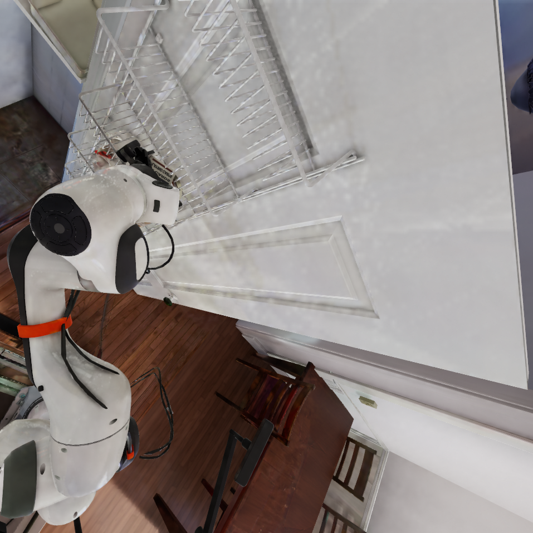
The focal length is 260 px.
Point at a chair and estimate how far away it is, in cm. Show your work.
Location: (266, 401)
Edges: (249, 424), (272, 372)
Size in the image = √((272 - 249)² + (424 - 372)²) = 57 px
Actual size ≈ 45.3 cm
Distance from the camera = focal length × actual size / size in the image = 260 × 45.3 / 57 = 206.6 cm
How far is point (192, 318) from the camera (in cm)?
224.8
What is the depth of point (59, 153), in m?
1.655
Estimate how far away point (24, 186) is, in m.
1.542
